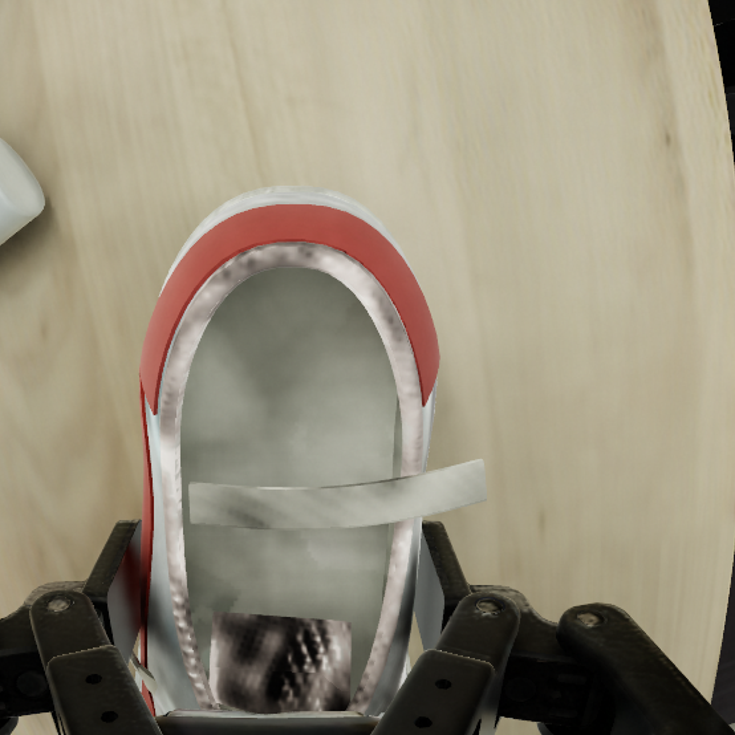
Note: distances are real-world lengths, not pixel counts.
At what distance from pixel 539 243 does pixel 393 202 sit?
5.1cm

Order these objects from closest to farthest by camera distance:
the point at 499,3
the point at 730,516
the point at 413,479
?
1. the point at 413,479
2. the point at 499,3
3. the point at 730,516

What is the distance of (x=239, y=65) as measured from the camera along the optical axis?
0.206m

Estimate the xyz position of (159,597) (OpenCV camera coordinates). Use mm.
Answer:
(-42, 48, 135)

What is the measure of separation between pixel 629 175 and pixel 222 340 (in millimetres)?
154

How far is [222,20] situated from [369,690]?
7.67 inches

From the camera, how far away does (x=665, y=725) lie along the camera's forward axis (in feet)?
0.288

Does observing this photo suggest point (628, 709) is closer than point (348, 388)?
Yes

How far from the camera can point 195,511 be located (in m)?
0.125

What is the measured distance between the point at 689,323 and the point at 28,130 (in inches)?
9.44

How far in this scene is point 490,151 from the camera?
22.0cm

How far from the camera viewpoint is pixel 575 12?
21.1cm

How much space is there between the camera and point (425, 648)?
5.70 inches

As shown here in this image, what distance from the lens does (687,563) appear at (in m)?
0.265

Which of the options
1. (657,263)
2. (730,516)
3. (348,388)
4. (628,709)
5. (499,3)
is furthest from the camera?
(730,516)

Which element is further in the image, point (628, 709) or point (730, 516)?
point (730, 516)

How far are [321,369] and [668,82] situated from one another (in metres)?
0.165

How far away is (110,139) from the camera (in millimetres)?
207

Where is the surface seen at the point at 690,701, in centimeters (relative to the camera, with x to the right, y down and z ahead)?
(5.1, 5.0, 9.2)

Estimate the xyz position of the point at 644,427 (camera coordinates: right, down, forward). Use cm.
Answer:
(10.4, 2.2, 24.8)

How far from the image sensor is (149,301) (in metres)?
0.220

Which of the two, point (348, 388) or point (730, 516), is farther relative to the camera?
point (730, 516)

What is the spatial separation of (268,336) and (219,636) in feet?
0.224
